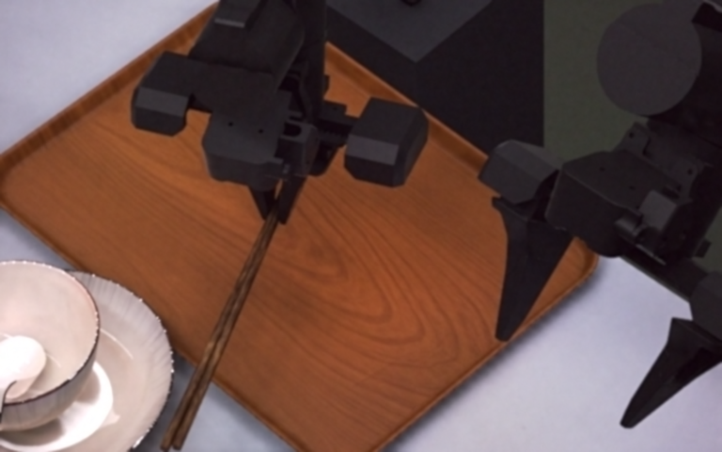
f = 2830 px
From this vantage point, how far off is the brown wooden chopstick at 169,436?

Maybe 1.76 m.

What's the depth to the point at 151,257?

It's roughly 1.93 m from the lens.

depth of the point at 239,189

Maybe 1.97 m.

